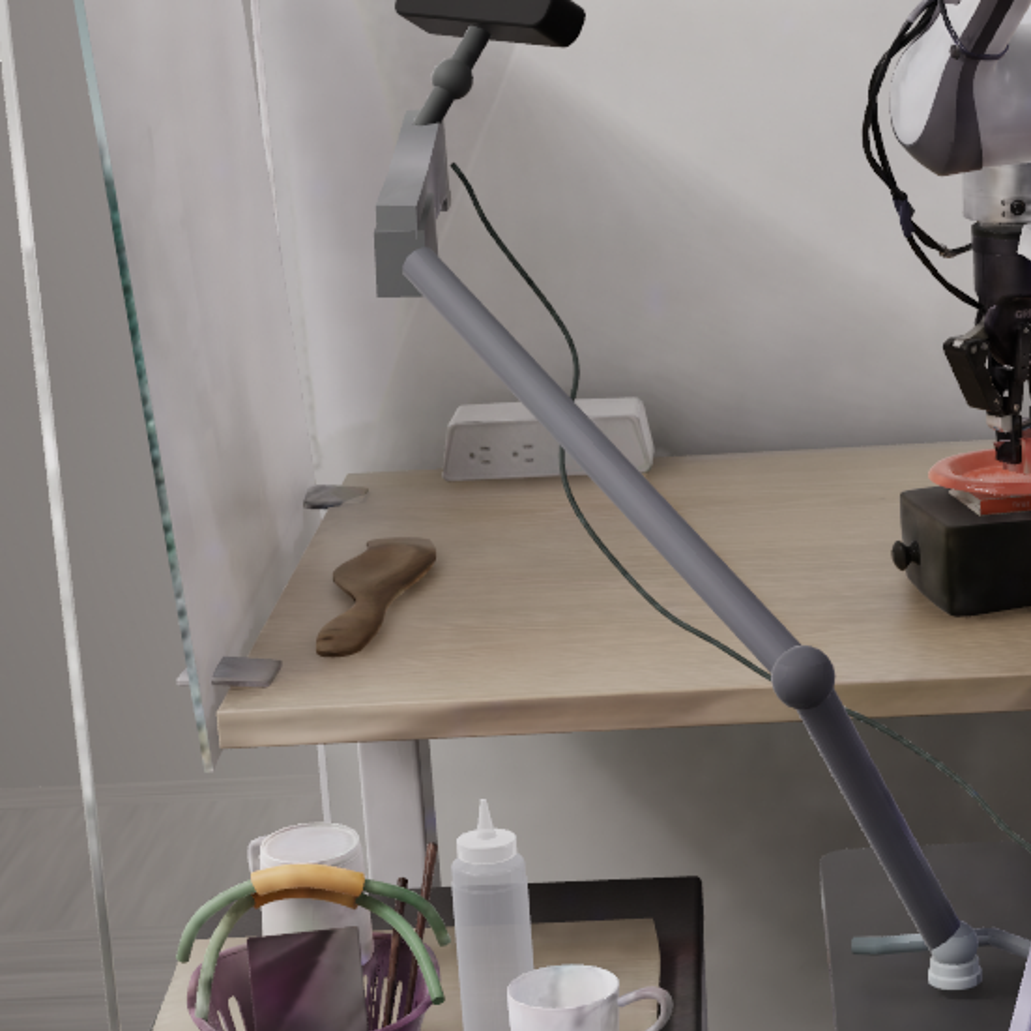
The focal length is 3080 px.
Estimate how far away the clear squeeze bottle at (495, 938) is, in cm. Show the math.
True size ≈ 4.9 cm
Edge pixels: (456, 942), (531, 936)
Apparent size = sqrt((531 - 456)^2 + (942 - 936)^2) = 75 px
Depth = focal length * true size / apparent size = 3080 * 4.9 / 75 = 201.2 cm
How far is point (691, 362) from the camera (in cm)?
284.2
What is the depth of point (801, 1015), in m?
3.01
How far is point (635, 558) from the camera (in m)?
2.48
